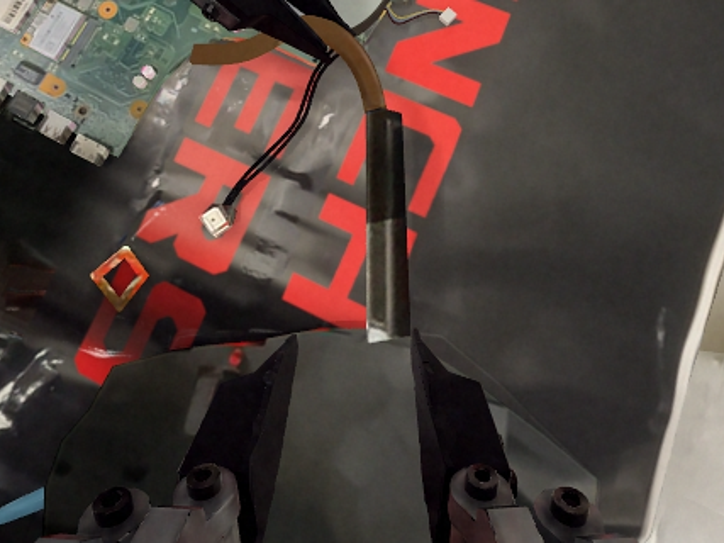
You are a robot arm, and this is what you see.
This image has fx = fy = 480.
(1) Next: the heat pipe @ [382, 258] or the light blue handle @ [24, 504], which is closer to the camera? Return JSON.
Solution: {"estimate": "heat pipe"}
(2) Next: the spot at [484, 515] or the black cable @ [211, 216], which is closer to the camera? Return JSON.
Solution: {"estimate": "spot at [484, 515]"}
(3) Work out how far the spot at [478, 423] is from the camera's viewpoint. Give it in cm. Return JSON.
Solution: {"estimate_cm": 9.3}
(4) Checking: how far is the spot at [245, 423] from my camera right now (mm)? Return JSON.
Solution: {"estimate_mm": 94}
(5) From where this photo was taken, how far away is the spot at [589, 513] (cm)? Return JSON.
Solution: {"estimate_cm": 7.3}
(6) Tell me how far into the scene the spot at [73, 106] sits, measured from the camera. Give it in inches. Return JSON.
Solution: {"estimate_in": 9.8}
